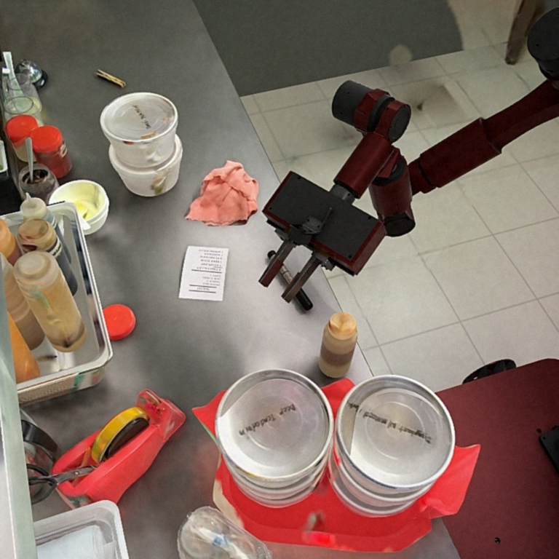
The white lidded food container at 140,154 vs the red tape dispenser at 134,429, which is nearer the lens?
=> red tape dispenser
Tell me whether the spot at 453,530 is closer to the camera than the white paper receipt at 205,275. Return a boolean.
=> false
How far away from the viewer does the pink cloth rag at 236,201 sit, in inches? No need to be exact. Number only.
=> 48
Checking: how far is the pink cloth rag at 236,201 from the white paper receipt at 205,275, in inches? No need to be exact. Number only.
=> 7
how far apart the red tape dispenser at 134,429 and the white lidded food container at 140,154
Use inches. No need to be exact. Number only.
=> 21
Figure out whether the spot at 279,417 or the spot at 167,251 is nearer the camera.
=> spot at 279,417
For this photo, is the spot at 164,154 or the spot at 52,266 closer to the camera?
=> spot at 52,266
